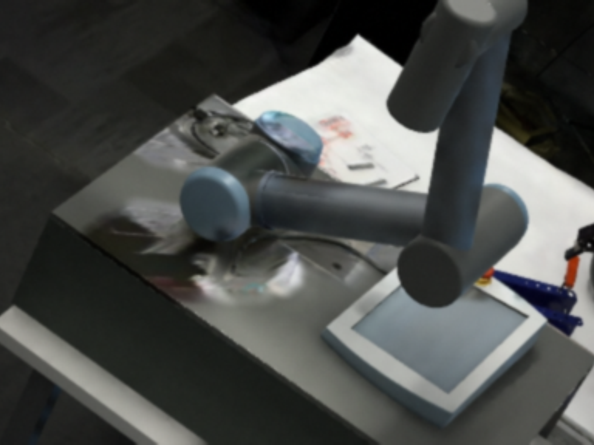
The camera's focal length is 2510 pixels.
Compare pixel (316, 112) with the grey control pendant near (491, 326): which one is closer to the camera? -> The grey control pendant near (491, 326)
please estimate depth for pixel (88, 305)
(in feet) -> 12.6 ft
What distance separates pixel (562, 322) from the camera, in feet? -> 14.3 ft
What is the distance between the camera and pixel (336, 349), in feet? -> 12.5 ft
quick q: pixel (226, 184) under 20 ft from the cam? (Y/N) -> Y
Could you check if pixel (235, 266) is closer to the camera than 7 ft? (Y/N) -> N
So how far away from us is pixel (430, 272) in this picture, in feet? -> 11.5 ft
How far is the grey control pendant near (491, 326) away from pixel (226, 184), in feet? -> 1.6 ft
